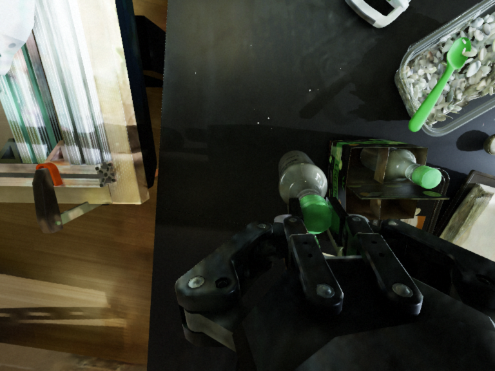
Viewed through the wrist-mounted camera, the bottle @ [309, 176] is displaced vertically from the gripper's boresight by 0.017 metres up.
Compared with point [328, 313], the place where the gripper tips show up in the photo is higher.
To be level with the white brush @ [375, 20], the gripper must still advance 0.235 metres.
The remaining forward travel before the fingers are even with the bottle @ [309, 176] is 0.035 metres.
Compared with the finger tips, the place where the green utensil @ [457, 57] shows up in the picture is higher.
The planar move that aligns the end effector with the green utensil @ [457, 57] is 0.250 metres right and 0.154 metres up.
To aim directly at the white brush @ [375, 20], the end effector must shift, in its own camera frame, up.
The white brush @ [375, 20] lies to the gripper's right.
